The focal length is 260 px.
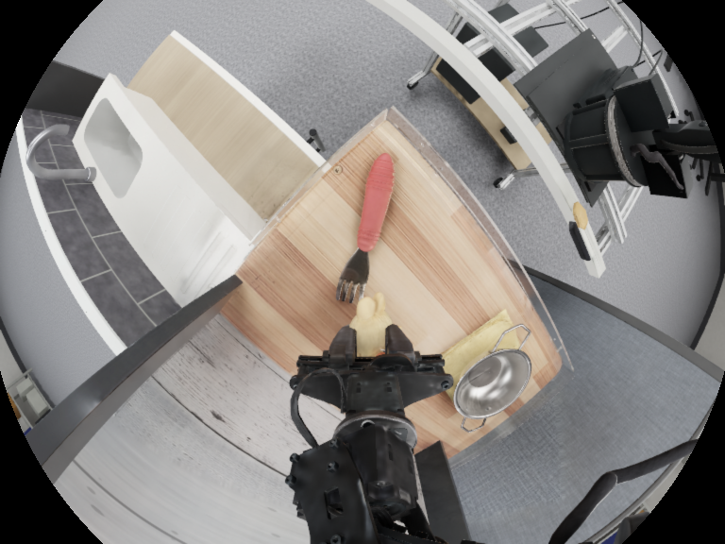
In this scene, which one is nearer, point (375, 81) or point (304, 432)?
point (304, 432)

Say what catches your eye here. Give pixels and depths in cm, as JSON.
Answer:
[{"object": "silver metal bowl", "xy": [482, 391], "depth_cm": 27.1}, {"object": "fork", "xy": [355, 270], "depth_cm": 23.4}]

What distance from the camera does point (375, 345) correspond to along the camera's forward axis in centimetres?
19.4

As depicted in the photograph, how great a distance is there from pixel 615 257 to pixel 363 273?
4.749ft

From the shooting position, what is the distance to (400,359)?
150 mm

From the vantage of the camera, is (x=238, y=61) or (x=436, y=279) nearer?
(x=436, y=279)

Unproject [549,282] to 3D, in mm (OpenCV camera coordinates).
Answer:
(411, 24, 464)

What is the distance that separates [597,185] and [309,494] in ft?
1.265

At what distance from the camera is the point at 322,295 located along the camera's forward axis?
0.241m

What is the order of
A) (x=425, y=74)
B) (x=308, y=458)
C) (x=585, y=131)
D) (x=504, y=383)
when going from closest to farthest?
(x=308, y=458) → (x=585, y=131) → (x=504, y=383) → (x=425, y=74)

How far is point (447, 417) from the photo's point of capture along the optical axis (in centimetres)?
28.9

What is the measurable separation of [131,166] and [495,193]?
38.81 inches

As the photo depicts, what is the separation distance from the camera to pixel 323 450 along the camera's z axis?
90mm

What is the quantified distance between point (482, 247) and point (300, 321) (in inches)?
7.61

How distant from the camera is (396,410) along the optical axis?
11.1 cm

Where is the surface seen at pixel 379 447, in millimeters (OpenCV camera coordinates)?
(7, 67, 83)

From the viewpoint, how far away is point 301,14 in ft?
1.976

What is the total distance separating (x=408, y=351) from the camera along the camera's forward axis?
16.0 cm
